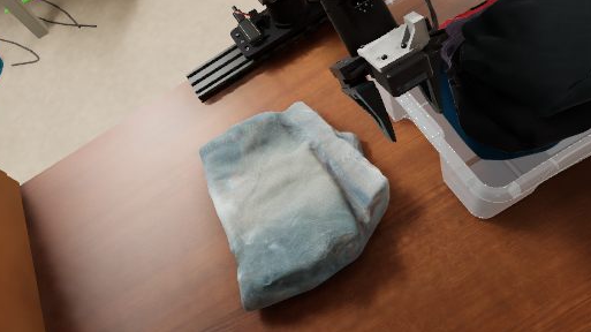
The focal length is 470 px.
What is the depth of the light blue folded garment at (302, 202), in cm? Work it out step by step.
Physical size ~ 23.9 cm
Opposite edges: (275, 112), (326, 280)
Size in the image = sqrt((326 - 275)**2 + (280 - 112)**2) = 176 px
Depth = focal length * physical size / size in the image = 470 * 23.9 / 176 = 63.8 cm
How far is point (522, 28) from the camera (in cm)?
56.1
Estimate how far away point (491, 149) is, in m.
0.564
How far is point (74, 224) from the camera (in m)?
0.755
